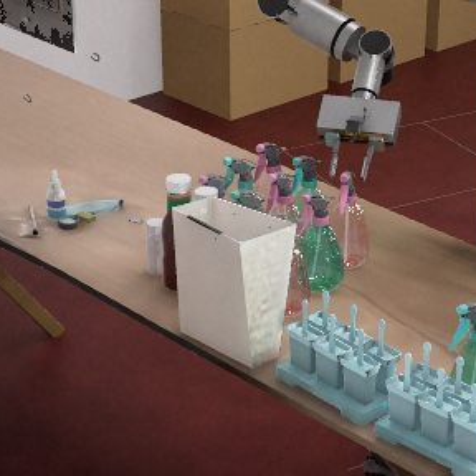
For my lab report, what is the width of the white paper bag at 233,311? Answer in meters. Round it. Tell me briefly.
Edge to edge, the white paper bag at 233,311 spans 0.2 meters.
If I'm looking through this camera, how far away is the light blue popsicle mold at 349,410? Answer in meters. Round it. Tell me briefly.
The range from the camera to the light blue popsicle mold at 349,410 is 2.2 meters.
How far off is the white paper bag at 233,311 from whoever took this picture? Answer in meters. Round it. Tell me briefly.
Measured from the camera, the white paper bag at 233,311 is 2.3 meters away.
